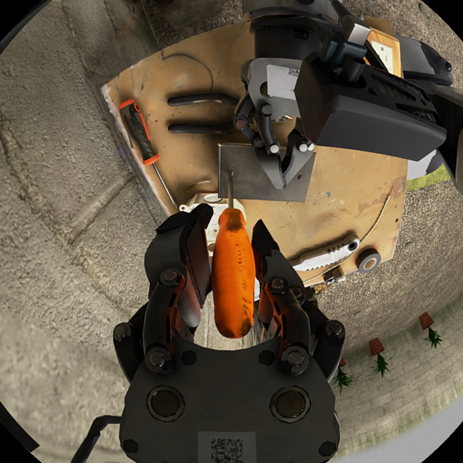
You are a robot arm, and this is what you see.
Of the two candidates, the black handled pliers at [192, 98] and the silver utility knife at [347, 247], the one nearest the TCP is the black handled pliers.
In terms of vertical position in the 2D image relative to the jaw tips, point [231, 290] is further down.
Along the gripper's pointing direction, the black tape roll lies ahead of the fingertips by 125 mm.
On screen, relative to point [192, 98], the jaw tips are lower.
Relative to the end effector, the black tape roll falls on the right.
